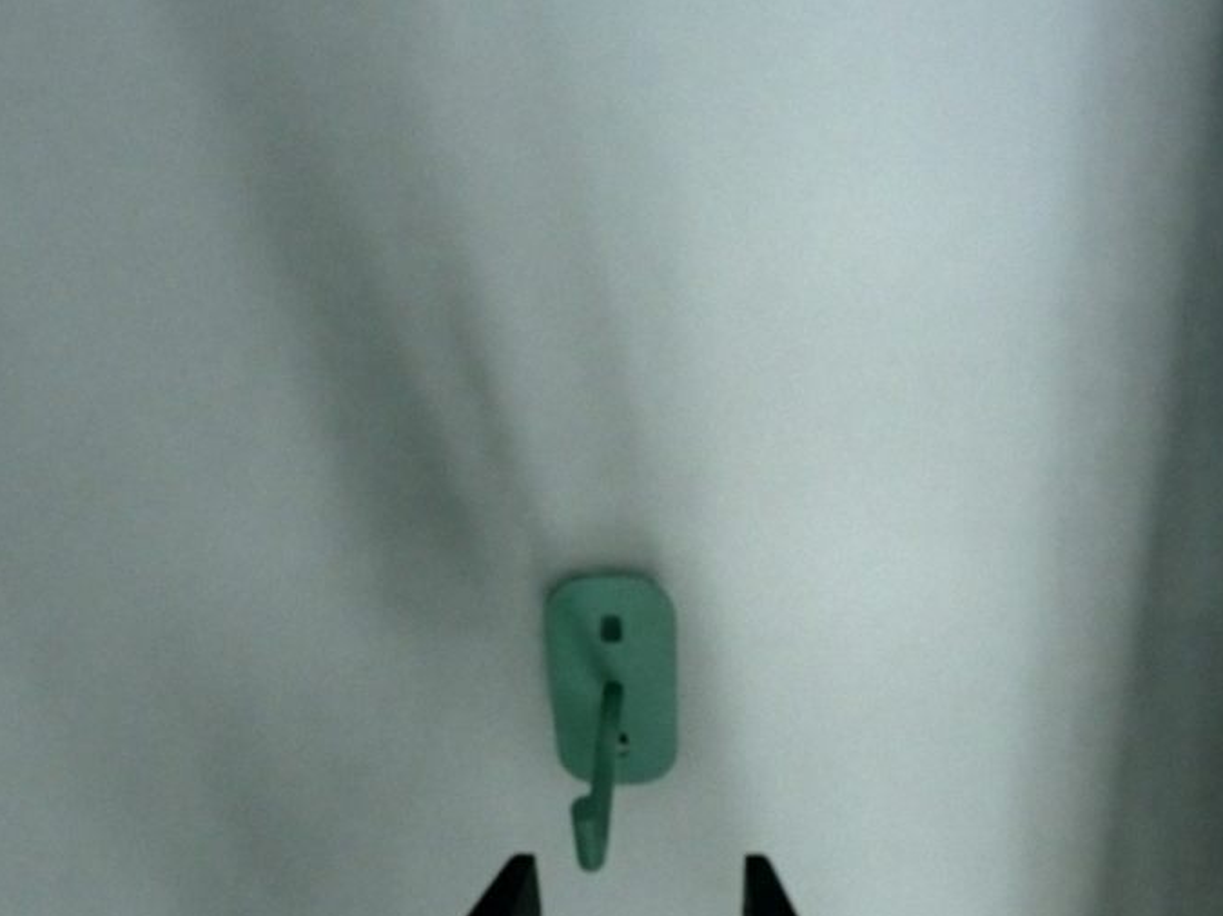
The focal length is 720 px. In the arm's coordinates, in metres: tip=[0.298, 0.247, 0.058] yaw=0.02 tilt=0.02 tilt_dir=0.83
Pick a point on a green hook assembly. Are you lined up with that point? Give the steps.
Green hook assembly: pixel (587, 730)
Going straight down, the gripper lands at: (650, 708)
Error right in the picture ≈ -0.012 m
Error up in the picture ≈ -0.005 m
Picture right, in the arm's axes = (cos(yaw), sin(yaw)) = (cos(0.02), sin(0.02)) = (1.000, 0.020)
Picture up, in the arm's axes = (-sin(yaw), cos(yaw)) = (-0.020, 1.000)
Move = error right · picture right + error up · picture up = -0.012 · (1.000, 0.020) + (-0.005) · (-0.020, 1.000) = (-0.012, -0.005) m
Target = tip + move = (0.298, 0.247) + (-0.012, -0.005) = (0.286, 0.242) m
Distance to move = √((-0.012)² + (-0.005)²) = 0.013 m
Lined up (within 0.02 m)? 0.013 < 0.02, so yes
